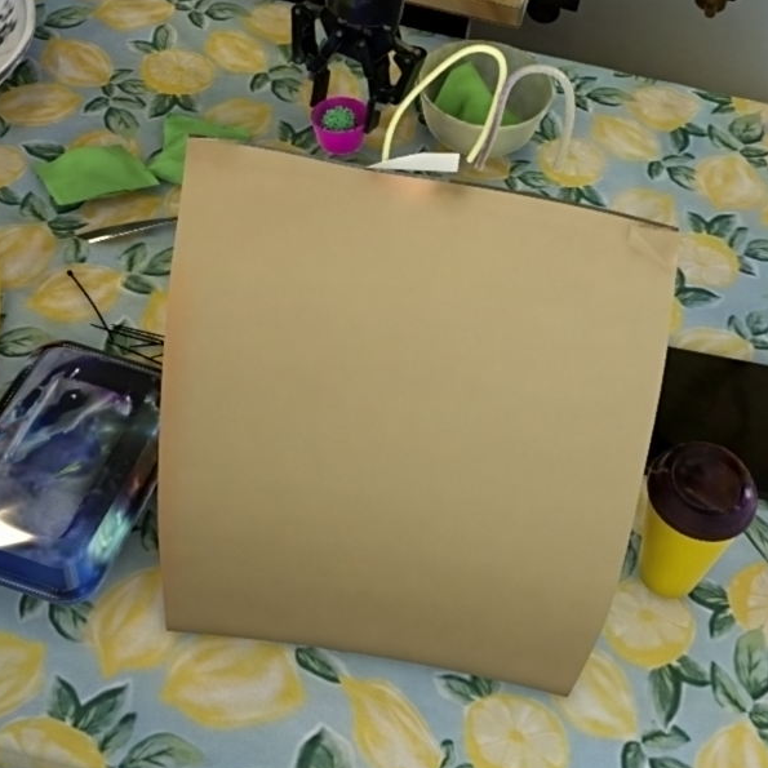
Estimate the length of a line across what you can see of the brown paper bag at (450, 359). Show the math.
True span ≈ 31.5 cm
Edge pixels: (166, 319), (660, 390)
Span in the image = √((660 - 166)² + (390 - 319)²) = 499 px
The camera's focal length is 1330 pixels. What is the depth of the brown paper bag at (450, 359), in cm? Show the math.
Depth = focal length × true span / span in the image = 1330 × 31.5 / 499 = 84.0 cm
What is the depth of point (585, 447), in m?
0.850
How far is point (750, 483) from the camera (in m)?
0.992
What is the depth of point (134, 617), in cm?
100.7
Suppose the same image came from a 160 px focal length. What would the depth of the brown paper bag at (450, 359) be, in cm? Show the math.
Depth = focal length × true span / span in the image = 160 × 31.5 / 499 = 10.1 cm
